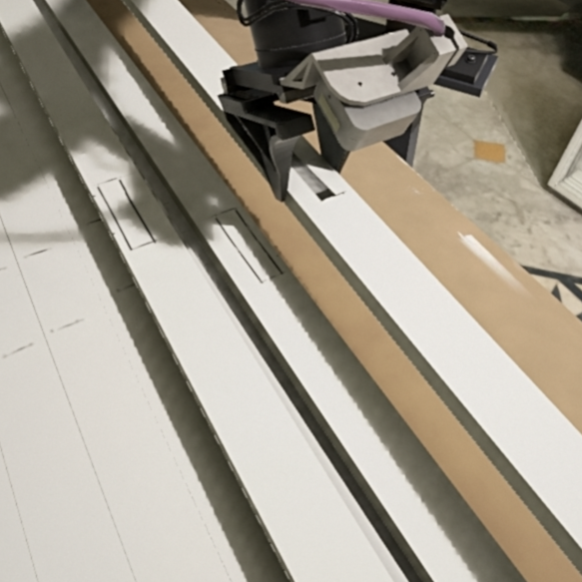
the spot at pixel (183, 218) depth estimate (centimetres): 52.1
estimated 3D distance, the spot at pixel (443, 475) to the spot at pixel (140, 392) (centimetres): 20.5
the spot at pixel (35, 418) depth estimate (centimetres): 40.8
